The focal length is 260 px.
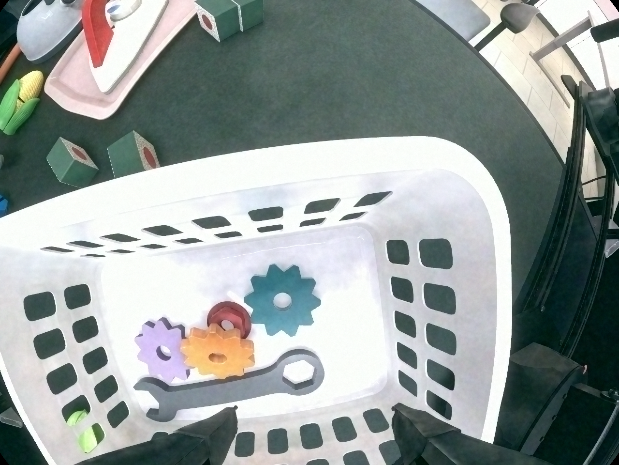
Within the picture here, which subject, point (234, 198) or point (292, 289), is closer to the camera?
point (234, 198)

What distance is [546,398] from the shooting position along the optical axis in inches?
4.76

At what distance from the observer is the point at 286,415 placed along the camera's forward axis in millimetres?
176

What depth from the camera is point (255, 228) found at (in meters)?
0.141

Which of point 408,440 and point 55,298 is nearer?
point 408,440

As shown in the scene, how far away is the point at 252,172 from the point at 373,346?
0.174 m

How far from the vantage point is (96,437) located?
145 mm

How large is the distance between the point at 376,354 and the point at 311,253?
100 mm

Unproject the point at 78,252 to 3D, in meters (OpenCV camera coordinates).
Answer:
(-0.140, 0.012, 0.114)

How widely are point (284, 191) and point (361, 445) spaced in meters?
0.173

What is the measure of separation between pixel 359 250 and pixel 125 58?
27.0 centimetres

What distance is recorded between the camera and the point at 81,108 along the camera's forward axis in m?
0.159

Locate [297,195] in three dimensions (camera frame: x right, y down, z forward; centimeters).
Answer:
(-0.4, -1.4, 9.6)

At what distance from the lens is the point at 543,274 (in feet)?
0.703

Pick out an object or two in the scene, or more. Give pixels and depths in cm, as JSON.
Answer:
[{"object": "white toy iron", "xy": [115, 45], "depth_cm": 14.6}, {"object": "pink tray", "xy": [80, 98], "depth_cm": 16.2}, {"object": "green block", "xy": [64, 164], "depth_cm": 13.4}, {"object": "orange gear", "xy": [234, 356], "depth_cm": 16.0}, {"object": "teal gear", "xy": [302, 315], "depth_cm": 17.6}, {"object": "toy spanner", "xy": [223, 393], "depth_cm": 16.7}]

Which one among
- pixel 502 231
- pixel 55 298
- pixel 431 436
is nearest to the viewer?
pixel 431 436

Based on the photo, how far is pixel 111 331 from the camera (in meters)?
0.160

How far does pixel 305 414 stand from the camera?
6.96 inches
